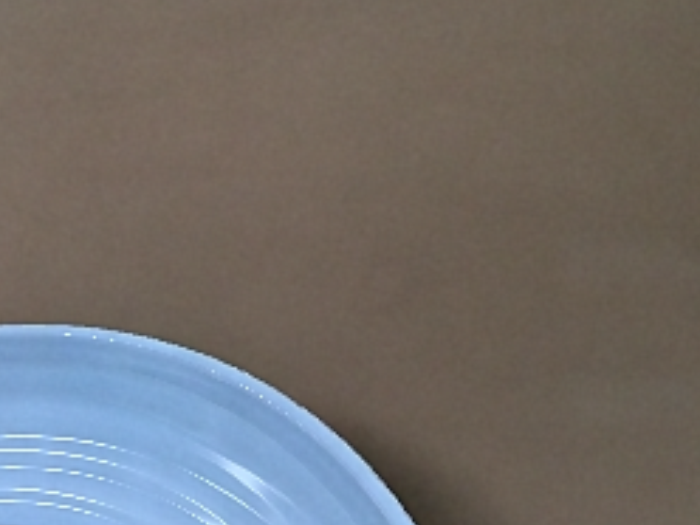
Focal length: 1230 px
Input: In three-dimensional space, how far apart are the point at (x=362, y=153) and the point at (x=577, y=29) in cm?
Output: 6
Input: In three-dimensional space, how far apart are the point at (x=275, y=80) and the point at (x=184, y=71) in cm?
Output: 3
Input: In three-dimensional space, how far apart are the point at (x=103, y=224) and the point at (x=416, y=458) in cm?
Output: 11
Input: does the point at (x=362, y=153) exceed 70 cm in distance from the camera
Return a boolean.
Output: false
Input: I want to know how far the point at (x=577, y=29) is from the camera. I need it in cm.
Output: 30
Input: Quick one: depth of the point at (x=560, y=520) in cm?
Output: 20
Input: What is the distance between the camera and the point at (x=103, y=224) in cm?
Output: 29
